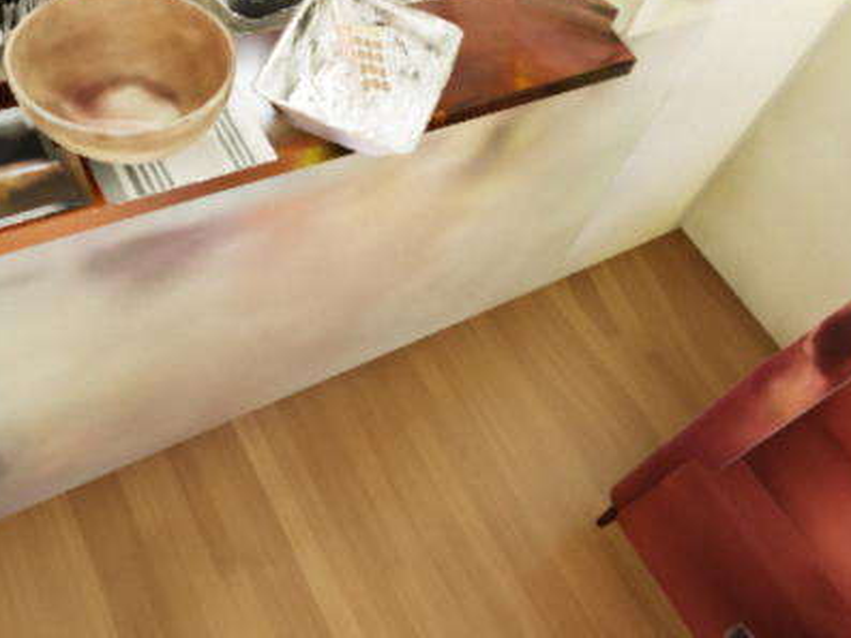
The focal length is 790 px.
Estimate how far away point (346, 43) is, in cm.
127.5
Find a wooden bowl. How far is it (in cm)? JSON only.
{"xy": [110, 82], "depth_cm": 113.7}
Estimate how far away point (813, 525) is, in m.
1.764
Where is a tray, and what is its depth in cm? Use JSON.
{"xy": [438, 35], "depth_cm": 133.3}
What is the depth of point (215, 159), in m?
1.127
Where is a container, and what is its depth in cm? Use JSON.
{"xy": [408, 61], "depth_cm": 134.0}
